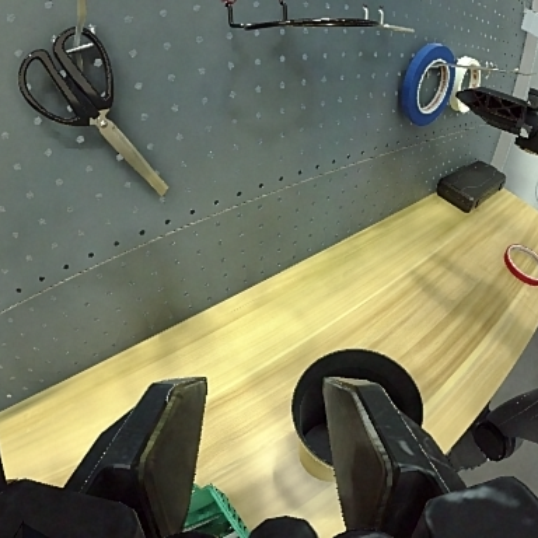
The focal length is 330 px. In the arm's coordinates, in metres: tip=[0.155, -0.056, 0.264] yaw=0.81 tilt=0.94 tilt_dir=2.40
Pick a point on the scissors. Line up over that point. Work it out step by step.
Scissors: pixel (76, 105)
Where the gripper would land: (271, 483)
Gap right in the image ~ -0.113 m
Gap up in the image ~ 0.139 m
Image right, in the arm's axes = (cos(yaw), sin(yaw)) = (cos(0.81), sin(0.81)) = (0.689, 0.724)
Image up, in the arm's axes = (-sin(yaw), cos(yaw)) = (-0.724, 0.689)
Move = gap right * image right + gap up * image up = -0.113 * (0.689, 0.724) + 0.139 * (-0.724, 0.689) = (-0.178, 0.014) m
Target = tip + move = (0.155, -0.056) + (-0.178, 0.014) = (-0.023, -0.042) m
Length of the move = sqrt((-0.178)**2 + 0.014**2) = 0.179 m
Lined up before moving (within 0.02 m)? 0.179 >= 0.02, so no
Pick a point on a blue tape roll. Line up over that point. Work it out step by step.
Blue tape roll: pixel (414, 109)
Where the gripper would land: (271, 483)
Gap right in the image ~ 0.185 m
Gap up in the image ~ 0.353 m
Image right, in the arm's axes = (cos(yaw), sin(yaw)) = (cos(0.81), sin(0.81)) = (0.689, 0.724)
Image up, in the arm's axes = (-sin(yaw), cos(yaw)) = (-0.724, 0.689)
Move = gap right * image right + gap up * image up = 0.185 * (0.689, 0.724) + 0.353 * (-0.724, 0.689) = (-0.128, 0.377) m
Target = tip + move = (0.155, -0.056) + (-0.128, 0.377) = (0.027, 0.321) m
Length of the move = sqrt((-0.128)**2 + 0.377**2) = 0.398 m
Lined up before moving (within 0.02 m)? 0.398 >= 0.02, so no
